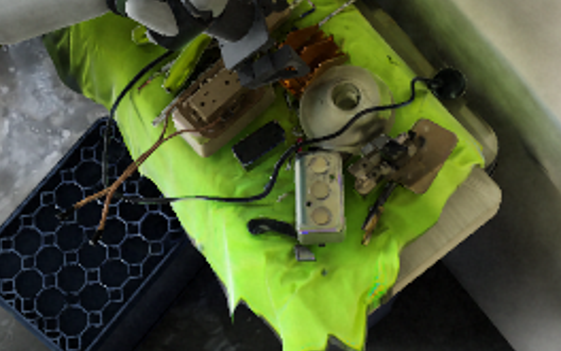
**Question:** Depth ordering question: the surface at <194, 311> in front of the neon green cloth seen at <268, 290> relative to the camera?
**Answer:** No

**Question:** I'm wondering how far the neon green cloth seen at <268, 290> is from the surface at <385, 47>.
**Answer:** roughly 1 foot

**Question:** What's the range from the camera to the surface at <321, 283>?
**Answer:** Roughly 4 feet from the viewpoint.

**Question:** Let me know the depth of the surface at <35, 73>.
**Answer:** It's roughly 9 feet from the lens.

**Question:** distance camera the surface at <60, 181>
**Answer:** About 8 feet.

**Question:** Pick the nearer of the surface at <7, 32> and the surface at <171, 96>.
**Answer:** The surface at <7, 32>, I think.

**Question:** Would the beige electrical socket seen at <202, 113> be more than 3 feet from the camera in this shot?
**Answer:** Yes

